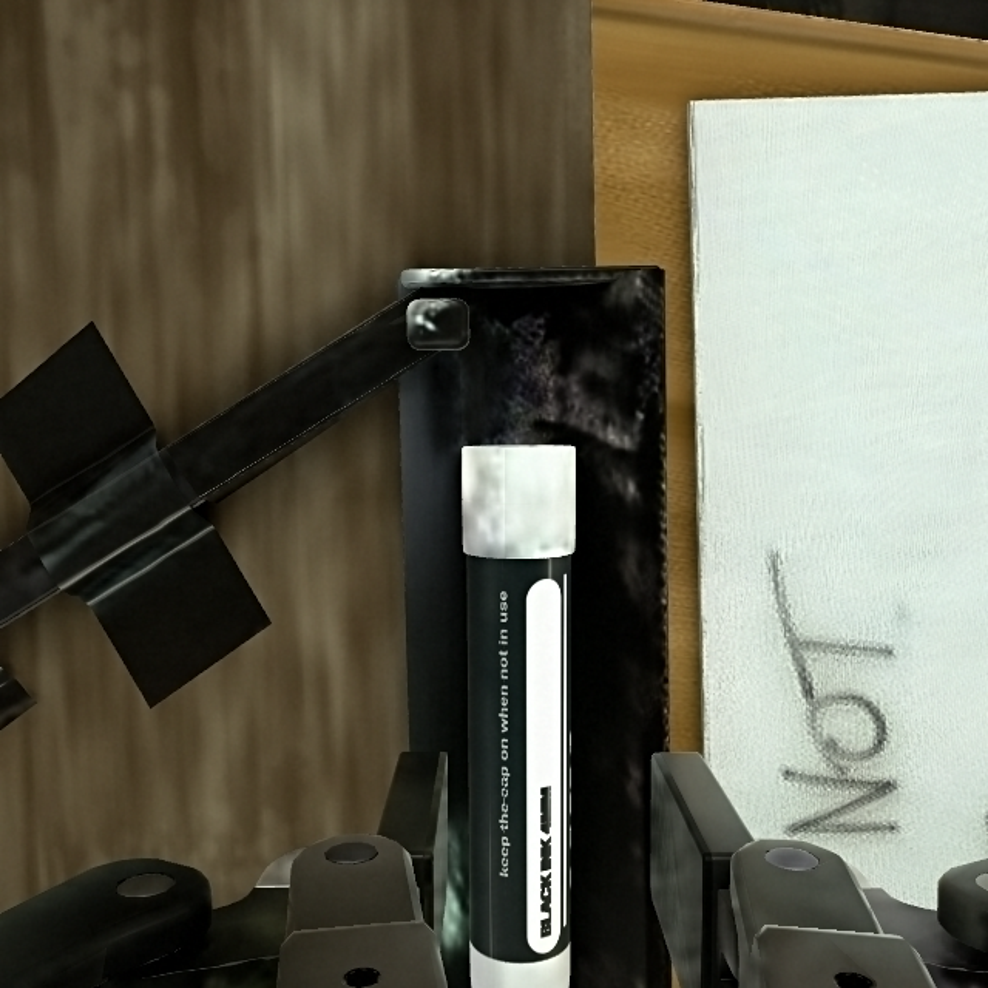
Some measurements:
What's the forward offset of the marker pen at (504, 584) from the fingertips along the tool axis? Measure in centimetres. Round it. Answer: 1
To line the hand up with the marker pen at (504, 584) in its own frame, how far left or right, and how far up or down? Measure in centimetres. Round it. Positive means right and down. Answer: -1, -3
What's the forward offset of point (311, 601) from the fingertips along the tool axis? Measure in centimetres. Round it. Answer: 3
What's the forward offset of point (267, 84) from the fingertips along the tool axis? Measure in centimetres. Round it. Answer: 3
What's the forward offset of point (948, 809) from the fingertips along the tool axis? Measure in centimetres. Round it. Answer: 23
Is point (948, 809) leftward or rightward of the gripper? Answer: right
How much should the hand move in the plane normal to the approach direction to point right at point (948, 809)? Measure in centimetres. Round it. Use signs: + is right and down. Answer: 16, 8
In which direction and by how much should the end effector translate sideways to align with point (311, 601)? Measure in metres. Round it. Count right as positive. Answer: -0.04
